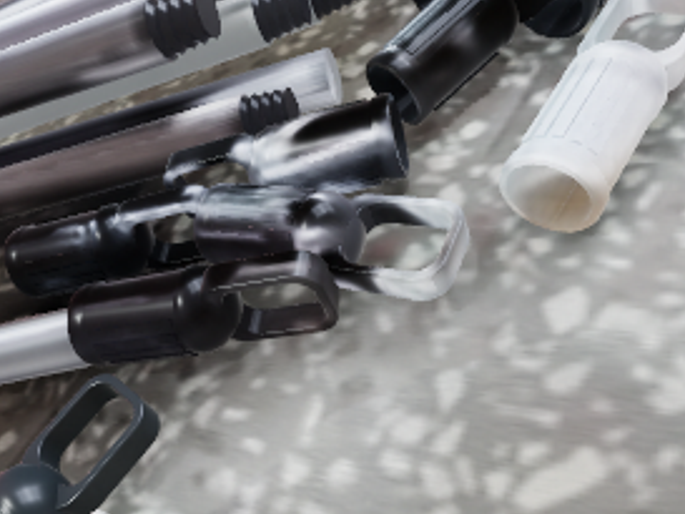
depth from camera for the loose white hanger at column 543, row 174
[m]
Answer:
0.201 meters
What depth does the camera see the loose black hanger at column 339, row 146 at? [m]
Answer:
0.210 meters
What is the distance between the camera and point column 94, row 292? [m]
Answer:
0.201 meters
